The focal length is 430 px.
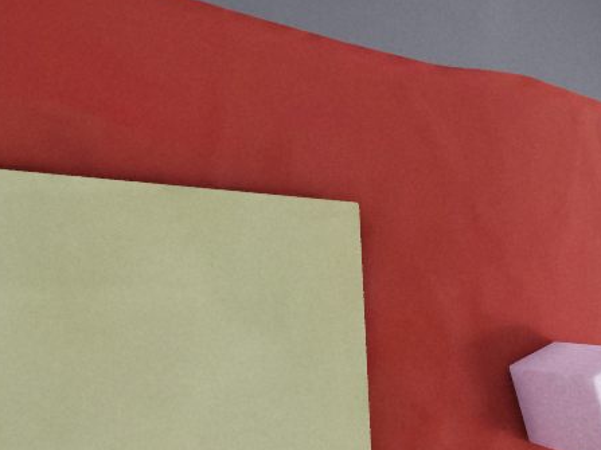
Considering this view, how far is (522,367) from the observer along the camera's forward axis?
0.322 metres

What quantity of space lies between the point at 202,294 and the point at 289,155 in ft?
0.352

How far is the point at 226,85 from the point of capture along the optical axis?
253mm

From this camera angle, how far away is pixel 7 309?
0.165 m

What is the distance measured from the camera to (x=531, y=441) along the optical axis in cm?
32.6

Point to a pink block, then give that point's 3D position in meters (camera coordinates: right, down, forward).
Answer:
(597, 423), at (0.186, 0.125, 0.284)

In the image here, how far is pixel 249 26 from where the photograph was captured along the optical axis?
0.268m

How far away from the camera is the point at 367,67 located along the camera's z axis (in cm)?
31.0

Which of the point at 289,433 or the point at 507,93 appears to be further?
the point at 507,93

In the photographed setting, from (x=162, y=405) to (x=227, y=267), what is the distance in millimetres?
71

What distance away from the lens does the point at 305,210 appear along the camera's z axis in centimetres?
24.2

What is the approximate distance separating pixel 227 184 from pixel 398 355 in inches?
6.16

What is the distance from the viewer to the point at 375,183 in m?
0.297

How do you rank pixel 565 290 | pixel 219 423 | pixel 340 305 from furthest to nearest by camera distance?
1. pixel 565 290
2. pixel 340 305
3. pixel 219 423

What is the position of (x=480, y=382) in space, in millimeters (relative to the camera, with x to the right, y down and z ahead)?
(127, 112, 314)

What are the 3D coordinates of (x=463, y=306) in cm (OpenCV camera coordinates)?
(11.6, 5.9, 31.8)

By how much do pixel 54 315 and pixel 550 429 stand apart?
0.328m

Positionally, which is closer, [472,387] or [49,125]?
[49,125]
